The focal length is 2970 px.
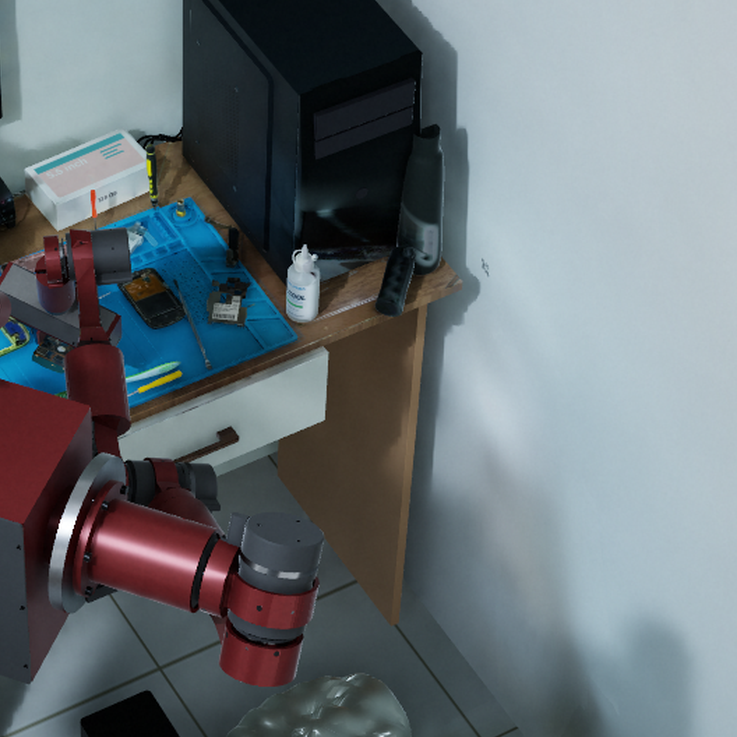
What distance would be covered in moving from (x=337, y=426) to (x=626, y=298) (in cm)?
92.2

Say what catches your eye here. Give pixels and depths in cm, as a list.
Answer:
- dark heat gun (423, 232): 398.9 cm
- blue silicone work mat (183, 256): 405.5 cm
- black computer case (268, 66): 380.0 cm
- white squeeze bottle (298, 298): 394.7 cm

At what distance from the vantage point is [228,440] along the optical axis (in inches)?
155.26

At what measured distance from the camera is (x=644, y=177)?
361.1 cm

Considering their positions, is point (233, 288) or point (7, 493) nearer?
point (7, 493)

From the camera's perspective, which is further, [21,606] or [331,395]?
[331,395]

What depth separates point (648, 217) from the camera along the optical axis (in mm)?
3637

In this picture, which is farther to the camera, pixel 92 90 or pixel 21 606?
pixel 92 90

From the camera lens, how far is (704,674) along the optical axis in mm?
3953

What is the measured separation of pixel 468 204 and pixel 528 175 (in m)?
0.202

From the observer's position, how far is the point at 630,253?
12.175 ft

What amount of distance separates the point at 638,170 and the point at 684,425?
0.346 meters

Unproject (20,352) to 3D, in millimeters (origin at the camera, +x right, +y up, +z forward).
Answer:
(-460, 21, 3919)

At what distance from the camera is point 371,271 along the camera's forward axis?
405.6 centimetres

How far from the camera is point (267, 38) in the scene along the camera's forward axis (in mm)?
3820

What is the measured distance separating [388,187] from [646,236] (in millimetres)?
431

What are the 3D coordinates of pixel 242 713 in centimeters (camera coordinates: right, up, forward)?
(-19.4, -53.1, 456.2)

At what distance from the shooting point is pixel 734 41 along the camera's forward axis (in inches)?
130.75
